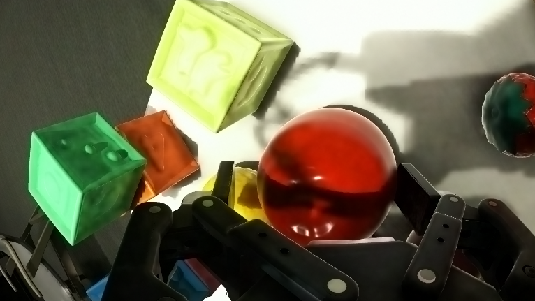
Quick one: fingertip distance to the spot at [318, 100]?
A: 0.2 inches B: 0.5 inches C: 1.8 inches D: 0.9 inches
C: 1.8 inches
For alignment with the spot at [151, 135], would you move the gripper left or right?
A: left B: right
A: left
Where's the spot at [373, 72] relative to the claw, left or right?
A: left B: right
B: right
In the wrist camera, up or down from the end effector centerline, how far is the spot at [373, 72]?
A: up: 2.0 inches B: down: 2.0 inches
A: up: 2.0 inches
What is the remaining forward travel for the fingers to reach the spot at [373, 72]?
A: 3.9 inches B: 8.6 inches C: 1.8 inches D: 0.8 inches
D: 0.8 inches
